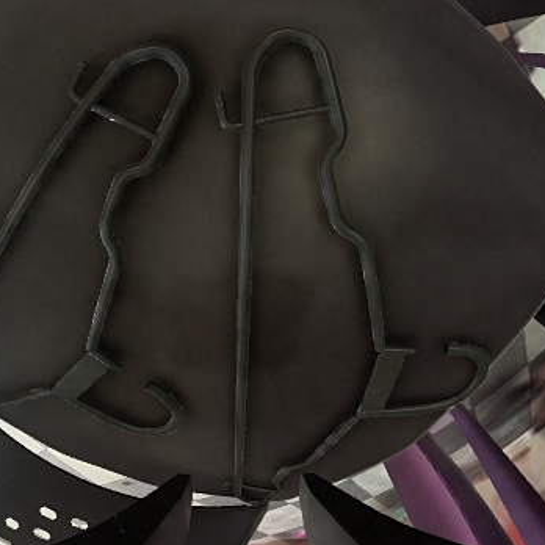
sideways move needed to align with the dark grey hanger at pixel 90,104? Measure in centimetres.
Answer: left: 6.3 cm
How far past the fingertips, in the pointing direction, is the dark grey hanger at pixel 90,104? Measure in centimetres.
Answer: roughly 4.2 cm
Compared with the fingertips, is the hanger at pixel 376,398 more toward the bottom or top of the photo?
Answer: top
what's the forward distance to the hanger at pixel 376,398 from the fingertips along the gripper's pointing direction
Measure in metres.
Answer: roughly 0.100 m
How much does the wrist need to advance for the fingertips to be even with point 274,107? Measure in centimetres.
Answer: roughly 5.4 cm
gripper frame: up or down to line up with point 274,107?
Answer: up
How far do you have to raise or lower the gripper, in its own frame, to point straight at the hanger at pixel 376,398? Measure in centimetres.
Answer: down: 2.8 cm
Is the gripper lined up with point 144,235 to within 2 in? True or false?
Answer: false
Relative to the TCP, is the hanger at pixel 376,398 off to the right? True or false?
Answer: true
